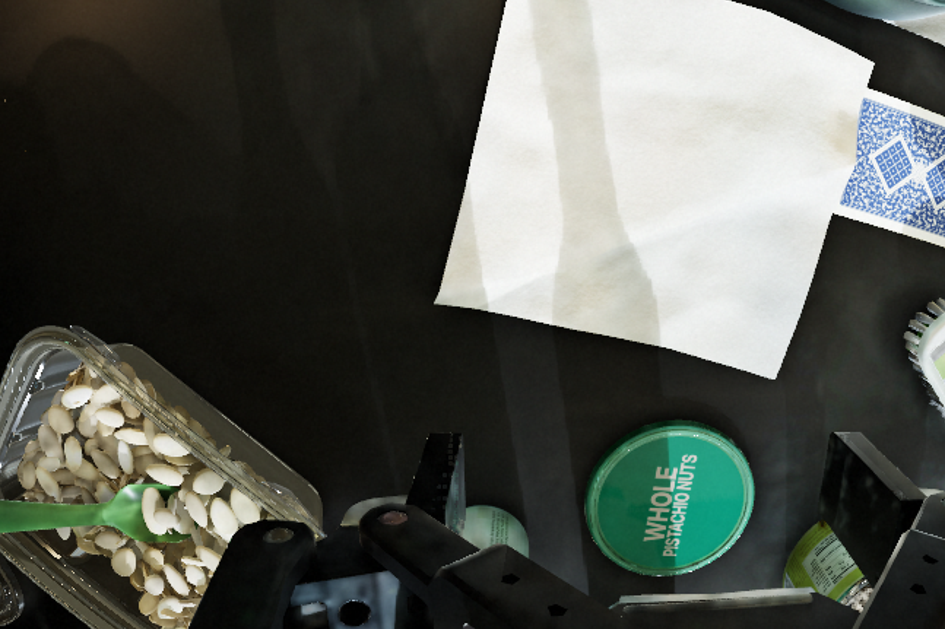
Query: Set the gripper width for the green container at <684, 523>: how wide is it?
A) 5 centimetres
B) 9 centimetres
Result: B)
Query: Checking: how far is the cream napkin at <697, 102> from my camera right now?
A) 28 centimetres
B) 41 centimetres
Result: A)
